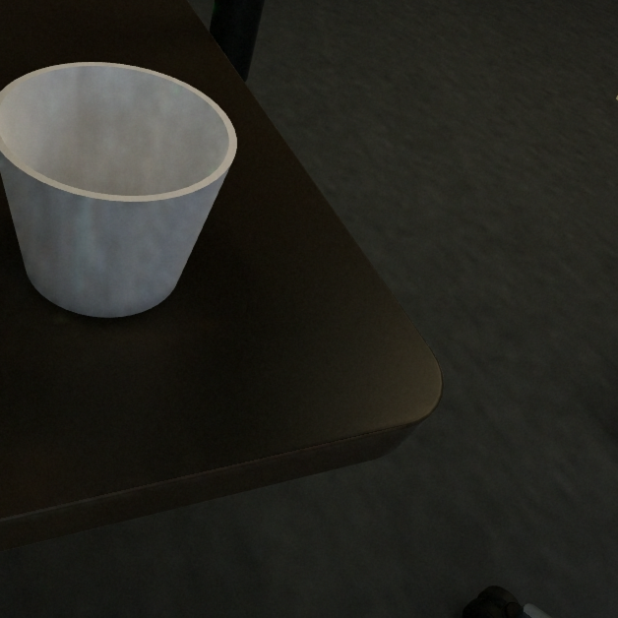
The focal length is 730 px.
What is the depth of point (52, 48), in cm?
29.0
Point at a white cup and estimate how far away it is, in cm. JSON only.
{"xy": [131, 226], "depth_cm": 16.7}
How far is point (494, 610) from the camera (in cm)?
95.2
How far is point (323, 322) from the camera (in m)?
0.210
